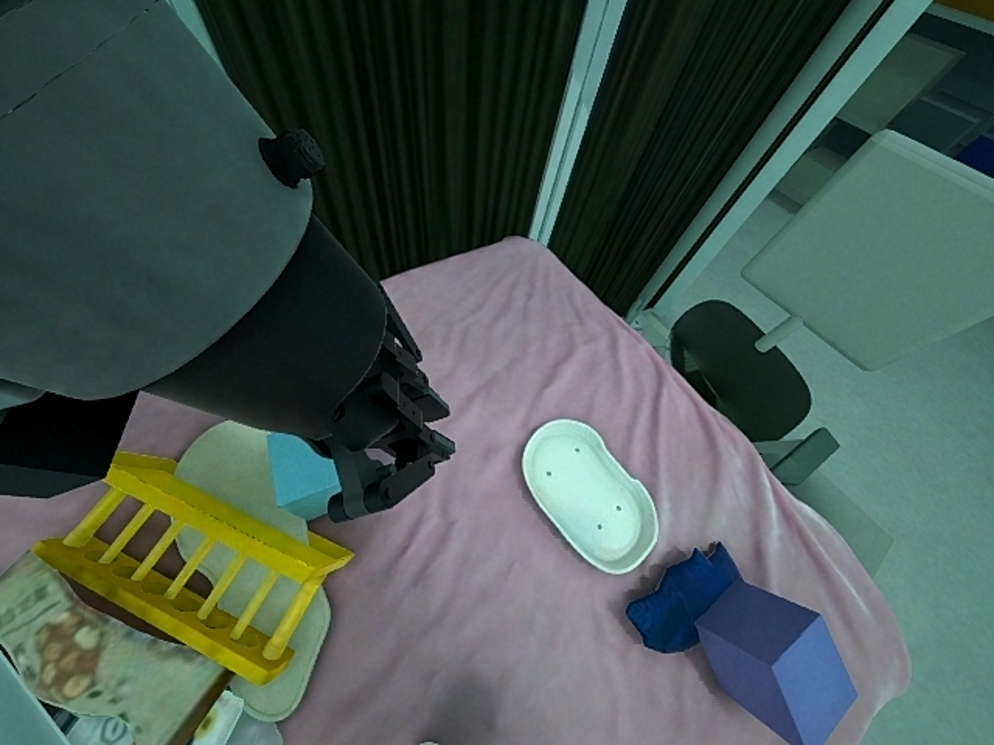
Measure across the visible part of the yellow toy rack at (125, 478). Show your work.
Actual span: about 20.7 cm
Opposite edges: (99, 500), (301, 617)
Span in the image = sqrt((301 - 99)^2 + (617 - 500)^2) = 233 px
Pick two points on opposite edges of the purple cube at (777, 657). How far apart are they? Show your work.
Actual span: about 10.7 cm
Opposite edges: (740, 706), (814, 611)
Span in the image = sqrt((814 - 740)^2 + (706 - 611)^2) = 120 px
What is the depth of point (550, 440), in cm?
41.0
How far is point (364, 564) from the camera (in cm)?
32.3
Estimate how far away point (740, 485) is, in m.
0.418
